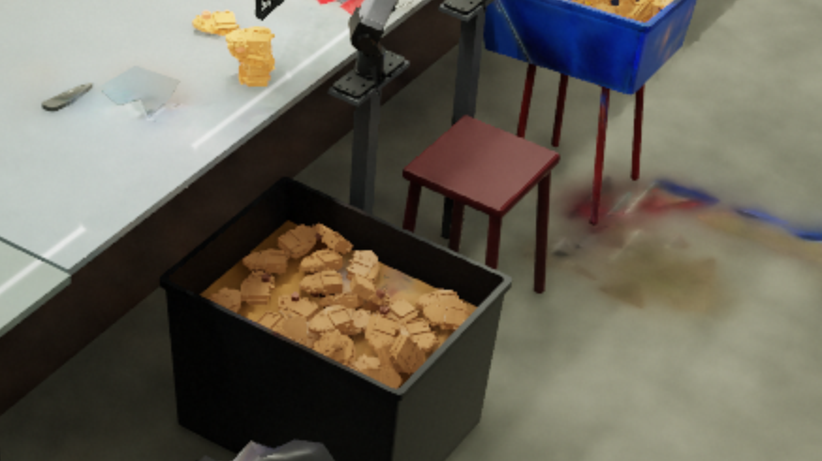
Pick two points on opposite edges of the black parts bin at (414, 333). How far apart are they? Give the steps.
Physical size ≈ 80.3 cm
Edges: (170, 269), (481, 416)
Size in pixels = √((481 - 170)² + (416 - 269)²) = 344 px
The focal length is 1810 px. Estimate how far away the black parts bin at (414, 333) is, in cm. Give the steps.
Distance = focal length × physical size / size in pixels = 1810 × 80.3 / 344 = 422.5 cm
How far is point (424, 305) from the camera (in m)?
4.069
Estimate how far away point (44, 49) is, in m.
4.031
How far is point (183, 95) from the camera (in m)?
3.956
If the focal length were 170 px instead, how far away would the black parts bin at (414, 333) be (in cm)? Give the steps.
Distance = focal length × physical size / size in pixels = 170 × 80.3 / 344 = 39.7 cm
